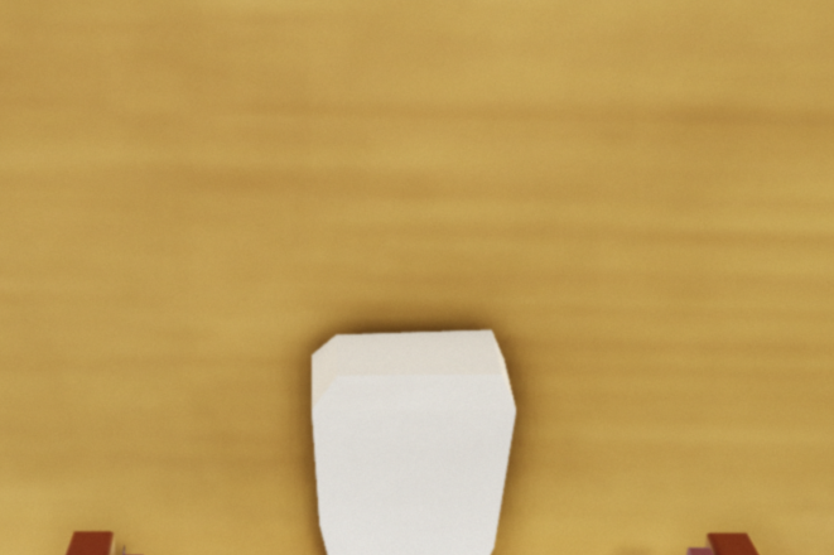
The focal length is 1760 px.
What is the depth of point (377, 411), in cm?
18.1
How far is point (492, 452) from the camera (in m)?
0.18
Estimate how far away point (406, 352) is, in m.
0.19
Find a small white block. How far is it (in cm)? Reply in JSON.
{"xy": [423, 545], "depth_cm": 18.5}
